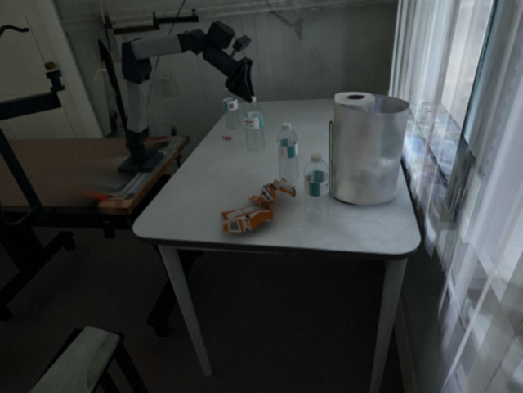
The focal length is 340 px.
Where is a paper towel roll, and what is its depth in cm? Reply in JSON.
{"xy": [364, 171], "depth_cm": 89.5}
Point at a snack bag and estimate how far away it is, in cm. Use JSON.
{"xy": [257, 214], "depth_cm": 91.0}
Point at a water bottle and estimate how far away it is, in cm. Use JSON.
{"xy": [311, 172], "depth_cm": 82.3}
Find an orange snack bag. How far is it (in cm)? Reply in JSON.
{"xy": [267, 188], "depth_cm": 96.6}
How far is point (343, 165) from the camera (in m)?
0.92
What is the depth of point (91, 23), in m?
2.17
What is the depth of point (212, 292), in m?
1.77
